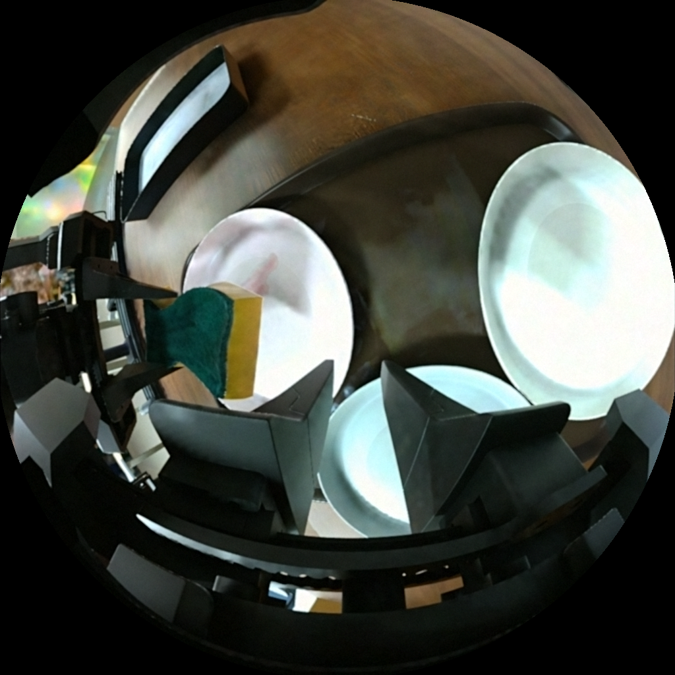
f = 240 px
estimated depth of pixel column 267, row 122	0.158 meters
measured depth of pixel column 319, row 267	0.167 meters
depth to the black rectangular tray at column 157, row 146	0.211 meters
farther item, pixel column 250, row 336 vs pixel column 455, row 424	Pixel column 250, row 336
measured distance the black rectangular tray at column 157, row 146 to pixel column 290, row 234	0.353 meters
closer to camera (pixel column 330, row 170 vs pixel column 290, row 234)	Pixel column 330, row 170
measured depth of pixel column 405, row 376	0.085 meters
